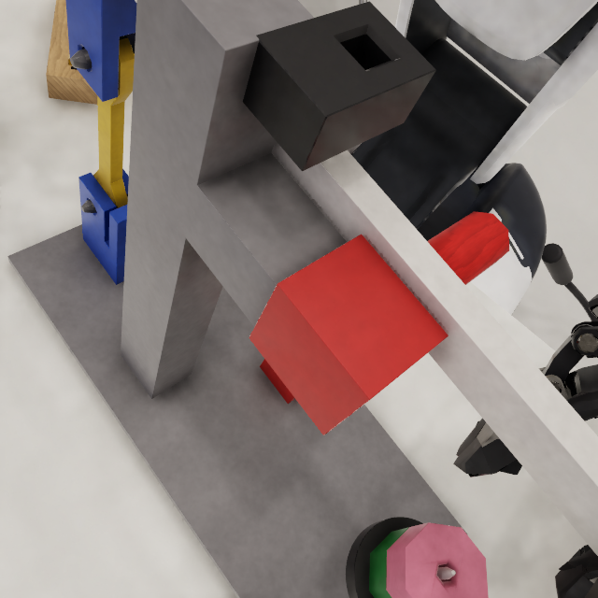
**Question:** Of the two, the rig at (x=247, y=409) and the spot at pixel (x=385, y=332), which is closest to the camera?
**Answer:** spot at pixel (x=385, y=332)

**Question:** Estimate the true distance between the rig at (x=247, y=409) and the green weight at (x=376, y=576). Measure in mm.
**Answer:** 136

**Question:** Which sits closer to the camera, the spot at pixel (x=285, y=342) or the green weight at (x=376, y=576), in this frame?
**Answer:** spot at pixel (x=285, y=342)

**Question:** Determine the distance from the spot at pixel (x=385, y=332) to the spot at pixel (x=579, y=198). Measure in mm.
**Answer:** 1784

